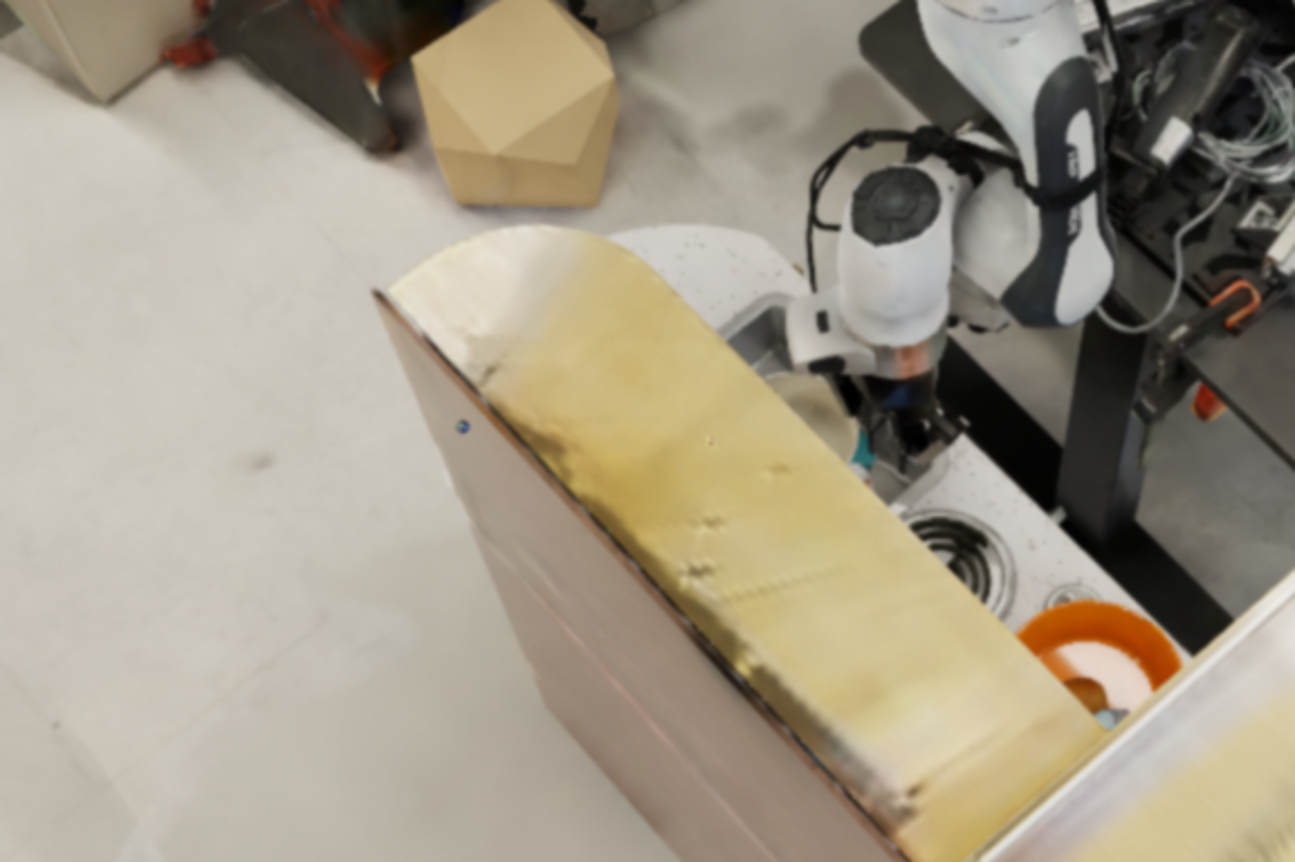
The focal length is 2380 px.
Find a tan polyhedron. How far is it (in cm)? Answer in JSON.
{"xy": [526, 81], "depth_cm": 283.6}
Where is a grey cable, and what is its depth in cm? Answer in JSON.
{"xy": [1278, 88], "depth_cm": 203.4}
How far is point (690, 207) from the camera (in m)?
2.957
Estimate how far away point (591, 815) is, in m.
2.648
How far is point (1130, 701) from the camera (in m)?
2.050
